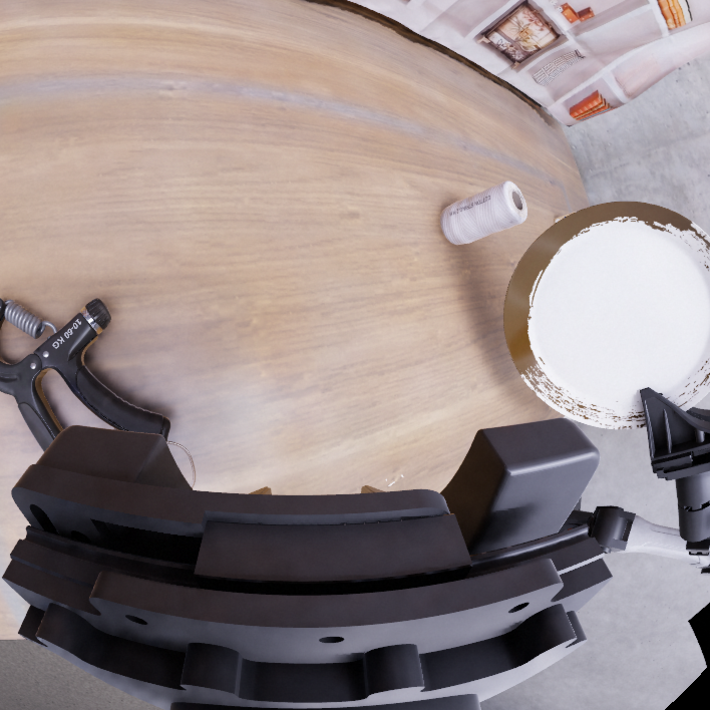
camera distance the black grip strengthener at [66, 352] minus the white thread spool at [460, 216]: -0.205 meters
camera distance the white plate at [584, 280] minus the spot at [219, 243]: 0.039 meters
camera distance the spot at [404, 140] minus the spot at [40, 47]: 0.246 meters
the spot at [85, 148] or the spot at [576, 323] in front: the spot at [85, 148]
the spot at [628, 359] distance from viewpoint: 0.314 meters
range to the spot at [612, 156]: 0.753 meters
